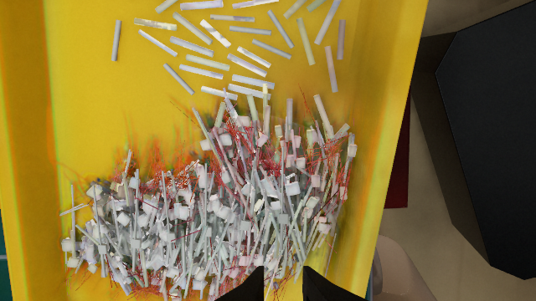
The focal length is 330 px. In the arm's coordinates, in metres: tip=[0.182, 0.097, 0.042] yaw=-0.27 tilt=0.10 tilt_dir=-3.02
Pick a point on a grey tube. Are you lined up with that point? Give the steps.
Grey tube: pixel (117, 38)
Spot straight below the gripper: (287, 215)
Gap right in the picture: about -0.117 m
Gap up in the picture: about 0.115 m
Picture right, in the arm's axes = (cos(yaw), sin(yaw)) = (cos(-0.27), sin(-0.27)) = (0.964, -0.267)
Picture up, in the arm's axes = (-sin(yaw), cos(yaw)) = (0.267, 0.964)
Move = gap right * picture right + gap up * picture up = -0.117 * (0.964, -0.267) + 0.115 * (0.267, 0.964) = (-0.082, 0.142) m
Goal = tip + move = (0.182, 0.097) + (-0.082, 0.142) = (0.100, 0.239) m
Length of the move = sqrt((-0.082)^2 + 0.142^2) = 0.164 m
Lined up (within 0.02 m)? 0.164 >= 0.02, so no
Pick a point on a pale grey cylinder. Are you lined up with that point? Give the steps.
Pale grey cylinder: pixel (208, 53)
Spot straight below the gripper: (287, 215)
Gap right in the picture: about -0.055 m
Gap up in the picture: about 0.105 m
Picture right, in the arm's axes = (cos(yaw), sin(yaw)) = (cos(-0.27), sin(-0.27)) = (0.964, -0.267)
Picture up, in the arm's axes = (-sin(yaw), cos(yaw)) = (0.267, 0.964)
Move = gap right * picture right + gap up * picture up = -0.055 * (0.964, -0.267) + 0.105 * (0.267, 0.964) = (-0.025, 0.116) m
Goal = tip + move = (0.182, 0.097) + (-0.025, 0.116) = (0.157, 0.213) m
Length of the move = sqrt((-0.025)^2 + 0.116^2) = 0.119 m
Lined up (within 0.02 m)? 0.119 >= 0.02, so no
